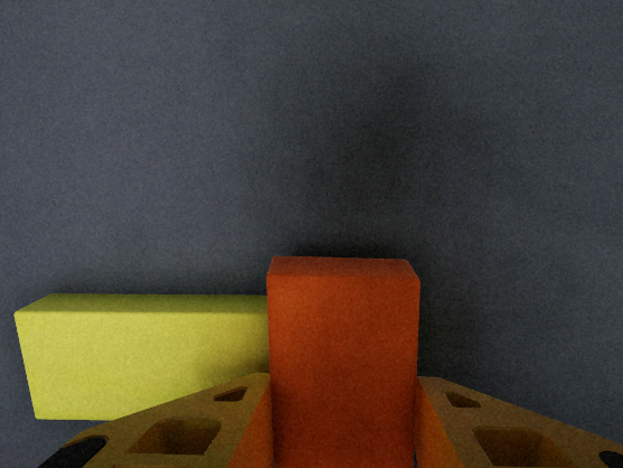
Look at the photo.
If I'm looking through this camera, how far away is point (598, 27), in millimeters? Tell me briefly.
In camera coordinates, point (598, 27) has a depth of 85 mm.
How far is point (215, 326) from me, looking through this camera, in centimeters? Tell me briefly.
The camera sees point (215, 326) at a depth of 9.8 cm.
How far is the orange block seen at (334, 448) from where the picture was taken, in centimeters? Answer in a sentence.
In this image, the depth of the orange block seen at (334, 448) is roughly 8.9 cm.
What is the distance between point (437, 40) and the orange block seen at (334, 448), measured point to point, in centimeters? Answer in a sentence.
In the real scene, point (437, 40) and the orange block seen at (334, 448) are separated by 9.0 cm, point to point.
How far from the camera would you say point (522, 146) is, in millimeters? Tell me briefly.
Looking through the camera, point (522, 146) is about 93 mm away.
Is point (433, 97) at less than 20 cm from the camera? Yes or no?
Yes.
